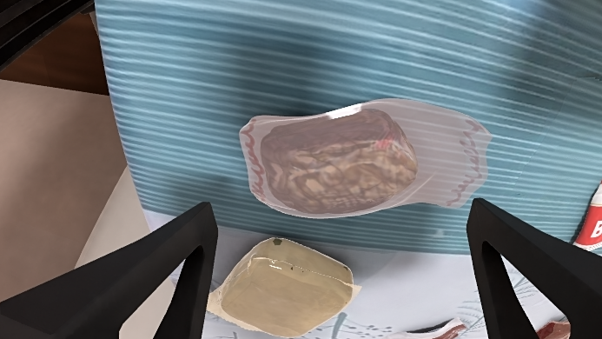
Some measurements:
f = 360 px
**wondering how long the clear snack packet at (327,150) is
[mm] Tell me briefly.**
About 89 mm.

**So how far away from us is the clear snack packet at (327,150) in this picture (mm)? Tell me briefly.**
Estimated at 126 mm.

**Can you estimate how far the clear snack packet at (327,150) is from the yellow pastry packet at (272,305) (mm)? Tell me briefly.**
106 mm or so.

